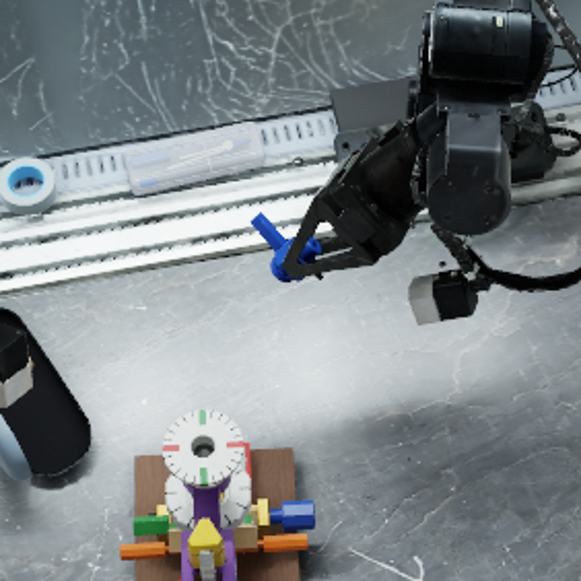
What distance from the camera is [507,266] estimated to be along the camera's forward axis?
149.2 cm

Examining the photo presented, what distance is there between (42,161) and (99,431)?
0.27 meters

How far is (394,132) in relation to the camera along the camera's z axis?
3.989ft

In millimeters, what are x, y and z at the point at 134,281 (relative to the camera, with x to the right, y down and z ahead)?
(-138, -8, 1486)

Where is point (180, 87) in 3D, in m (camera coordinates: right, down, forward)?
(-0.104, -0.193, 1.581)

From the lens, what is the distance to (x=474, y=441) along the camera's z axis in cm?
141.1

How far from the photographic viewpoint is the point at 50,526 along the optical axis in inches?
54.29

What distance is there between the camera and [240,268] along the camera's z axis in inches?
58.74

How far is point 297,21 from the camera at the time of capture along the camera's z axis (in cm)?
161.8

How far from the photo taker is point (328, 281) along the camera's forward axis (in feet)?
4.88

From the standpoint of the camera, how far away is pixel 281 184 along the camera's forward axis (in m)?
1.53

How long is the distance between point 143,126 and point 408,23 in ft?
0.93

